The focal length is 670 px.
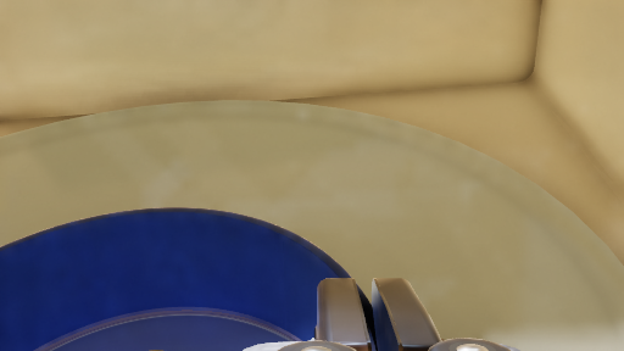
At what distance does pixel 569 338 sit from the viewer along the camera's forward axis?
19.3 cm

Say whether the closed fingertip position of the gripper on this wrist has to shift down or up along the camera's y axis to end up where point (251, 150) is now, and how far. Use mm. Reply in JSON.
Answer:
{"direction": "up", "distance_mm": 41}

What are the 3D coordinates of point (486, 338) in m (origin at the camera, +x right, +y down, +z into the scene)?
(0.051, 0.047, 0.196)

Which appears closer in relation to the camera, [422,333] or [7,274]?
[422,333]

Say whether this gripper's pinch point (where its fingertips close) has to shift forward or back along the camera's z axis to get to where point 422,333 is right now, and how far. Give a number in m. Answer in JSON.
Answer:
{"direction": "back", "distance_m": 0.032}

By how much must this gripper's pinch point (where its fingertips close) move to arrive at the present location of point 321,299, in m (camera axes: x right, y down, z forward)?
(-0.009, -0.009, -0.015)

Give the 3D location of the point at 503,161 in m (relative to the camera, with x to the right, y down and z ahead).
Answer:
(0.083, -0.006, 0.291)

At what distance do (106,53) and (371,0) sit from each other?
0.136 m

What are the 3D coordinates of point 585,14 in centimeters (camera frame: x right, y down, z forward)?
(11.6, -6.8, 28.6)

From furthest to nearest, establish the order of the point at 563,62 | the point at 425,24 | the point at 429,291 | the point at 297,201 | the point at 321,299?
the point at 425,24, the point at 563,62, the point at 297,201, the point at 429,291, the point at 321,299

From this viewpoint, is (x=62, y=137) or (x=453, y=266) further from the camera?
(x=62, y=137)

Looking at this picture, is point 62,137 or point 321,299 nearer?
point 321,299

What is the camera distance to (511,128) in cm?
31.6

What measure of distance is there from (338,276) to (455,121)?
8.18 inches

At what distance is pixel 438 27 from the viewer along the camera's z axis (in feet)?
1.122

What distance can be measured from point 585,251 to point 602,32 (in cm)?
9.9

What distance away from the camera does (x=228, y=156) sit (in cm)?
29.8

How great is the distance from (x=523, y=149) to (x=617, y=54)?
0.058 metres

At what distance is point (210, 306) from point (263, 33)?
0.657ft

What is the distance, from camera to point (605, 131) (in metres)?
0.275

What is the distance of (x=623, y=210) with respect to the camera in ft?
0.832

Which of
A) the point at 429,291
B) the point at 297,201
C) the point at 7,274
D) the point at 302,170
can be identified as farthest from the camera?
the point at 302,170

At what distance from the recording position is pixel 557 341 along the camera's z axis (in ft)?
0.632

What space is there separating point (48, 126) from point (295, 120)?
0.398 feet

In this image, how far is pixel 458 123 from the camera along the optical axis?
32.3 cm

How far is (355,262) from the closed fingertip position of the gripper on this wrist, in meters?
0.100

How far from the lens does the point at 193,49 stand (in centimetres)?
34.4
